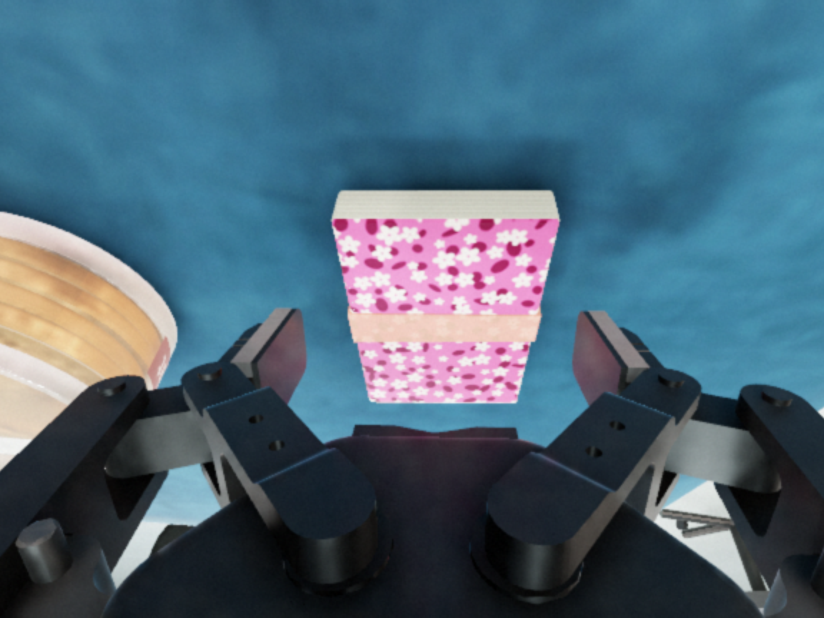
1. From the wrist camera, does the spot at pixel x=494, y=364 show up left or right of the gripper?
right
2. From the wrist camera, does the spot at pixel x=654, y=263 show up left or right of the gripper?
right
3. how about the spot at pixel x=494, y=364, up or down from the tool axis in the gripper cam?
down
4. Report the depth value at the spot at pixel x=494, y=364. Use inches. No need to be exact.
approx. 7 inches
